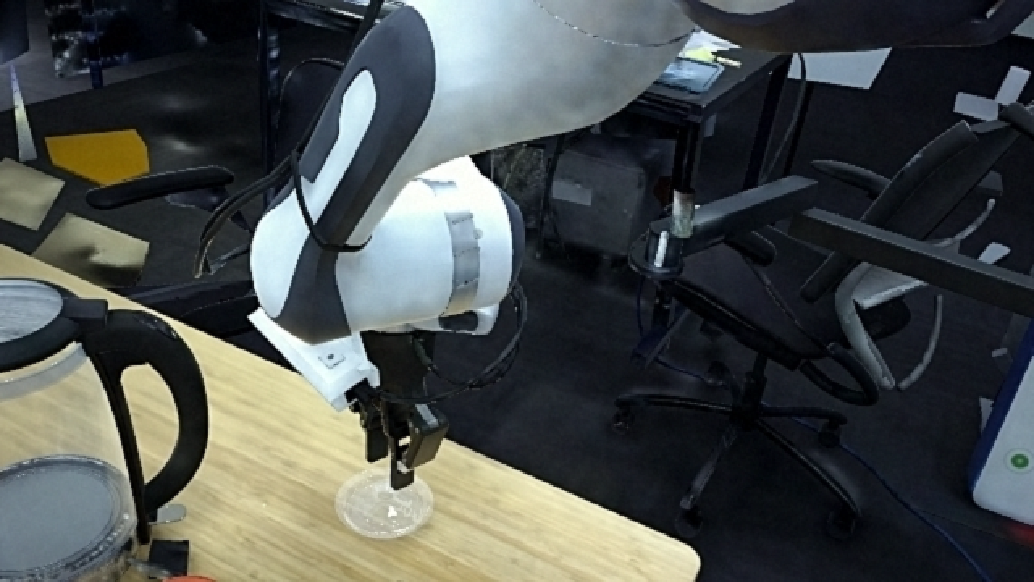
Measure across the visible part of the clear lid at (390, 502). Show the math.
Actual size ≈ 9.0 cm
Endpoints: (336, 502), (432, 502)
Size in the image = 432 - 336 = 96 px
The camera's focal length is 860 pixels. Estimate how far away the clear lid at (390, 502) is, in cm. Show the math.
Distance = focal length × actual size / size in the image = 860 × 9.0 / 96 = 80.6 cm
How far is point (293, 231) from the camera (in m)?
0.50
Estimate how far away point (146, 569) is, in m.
0.72
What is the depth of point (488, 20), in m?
0.37
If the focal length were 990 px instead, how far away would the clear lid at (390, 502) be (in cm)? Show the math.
Distance = focal length × actual size / size in the image = 990 × 9.0 / 96 = 92.8 cm
